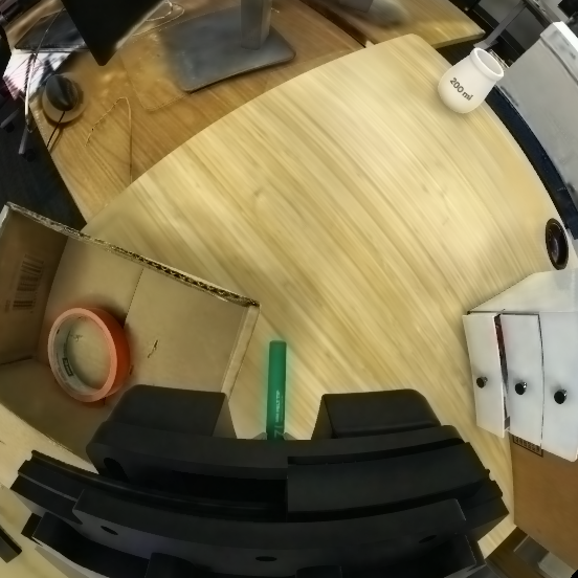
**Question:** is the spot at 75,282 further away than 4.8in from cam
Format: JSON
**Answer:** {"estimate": true}

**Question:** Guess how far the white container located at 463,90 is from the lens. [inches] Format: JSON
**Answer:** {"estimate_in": 11.0}

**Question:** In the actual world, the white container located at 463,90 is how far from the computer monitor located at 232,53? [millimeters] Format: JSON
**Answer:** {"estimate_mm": 372}

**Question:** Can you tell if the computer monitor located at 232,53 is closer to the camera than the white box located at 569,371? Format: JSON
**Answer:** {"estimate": false}

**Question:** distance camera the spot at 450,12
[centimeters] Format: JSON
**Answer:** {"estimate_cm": 43.8}

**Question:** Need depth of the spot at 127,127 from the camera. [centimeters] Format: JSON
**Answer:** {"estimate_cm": 34.9}

